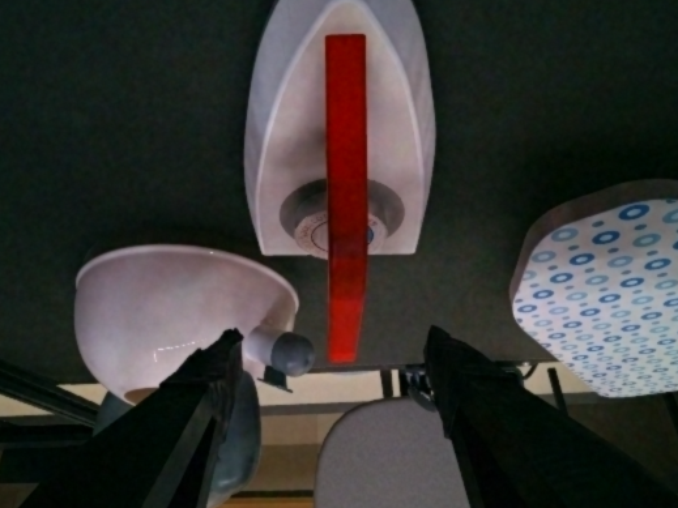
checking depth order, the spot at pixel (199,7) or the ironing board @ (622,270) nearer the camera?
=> spot at pixel (199,7)
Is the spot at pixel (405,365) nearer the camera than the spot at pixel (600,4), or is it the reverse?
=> spot at pixel (600,4)
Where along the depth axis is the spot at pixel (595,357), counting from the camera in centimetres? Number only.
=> 29.7
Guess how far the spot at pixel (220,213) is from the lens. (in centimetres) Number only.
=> 21.8
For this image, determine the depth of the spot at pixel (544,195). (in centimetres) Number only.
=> 21.4
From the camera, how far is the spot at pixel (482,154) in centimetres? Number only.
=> 19.0
